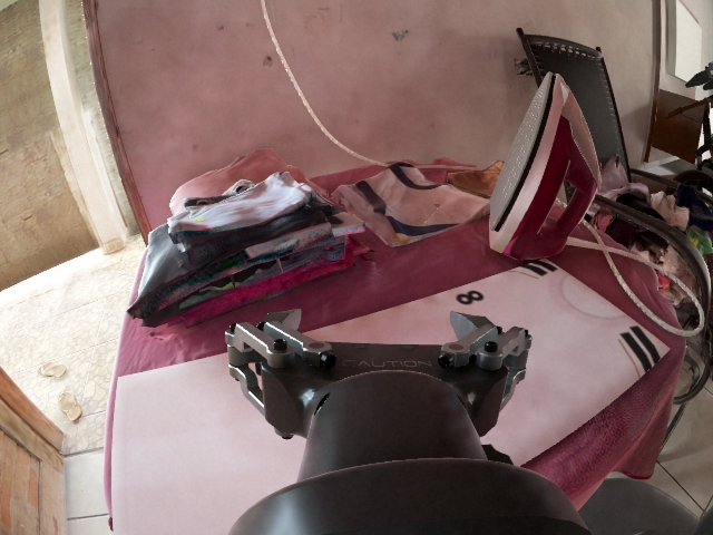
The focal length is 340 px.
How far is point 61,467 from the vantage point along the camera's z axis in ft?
2.324

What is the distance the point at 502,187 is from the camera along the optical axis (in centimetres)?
36.7

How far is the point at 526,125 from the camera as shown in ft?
1.069

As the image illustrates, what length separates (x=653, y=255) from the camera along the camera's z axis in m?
0.577

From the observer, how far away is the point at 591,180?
0.308 metres

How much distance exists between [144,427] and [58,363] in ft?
5.269

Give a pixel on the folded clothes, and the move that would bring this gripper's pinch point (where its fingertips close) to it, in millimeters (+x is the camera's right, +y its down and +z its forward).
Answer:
(172, 276), offset (-194, -21, 63)

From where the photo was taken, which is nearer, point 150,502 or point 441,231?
point 150,502

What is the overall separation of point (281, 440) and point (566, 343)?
250 mm

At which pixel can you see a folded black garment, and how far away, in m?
[206, 242], 0.296 m

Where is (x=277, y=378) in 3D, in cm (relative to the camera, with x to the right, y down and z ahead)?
(-2.6, 3.7, 10.6)

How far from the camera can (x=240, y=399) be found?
24.4 centimetres

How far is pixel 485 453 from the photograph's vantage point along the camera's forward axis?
0.207 feet

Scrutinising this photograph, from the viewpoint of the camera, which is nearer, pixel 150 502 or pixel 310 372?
pixel 310 372

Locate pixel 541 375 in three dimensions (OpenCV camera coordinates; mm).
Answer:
(149, 86, 233)

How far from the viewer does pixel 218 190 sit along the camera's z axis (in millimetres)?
507

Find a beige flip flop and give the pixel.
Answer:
(64, 405)

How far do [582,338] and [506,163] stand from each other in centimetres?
23.8

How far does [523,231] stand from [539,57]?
2.297ft

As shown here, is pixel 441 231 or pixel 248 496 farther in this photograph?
pixel 441 231

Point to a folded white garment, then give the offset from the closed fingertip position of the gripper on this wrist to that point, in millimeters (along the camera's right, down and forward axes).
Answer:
[285,201], offset (-93, -105, 137)
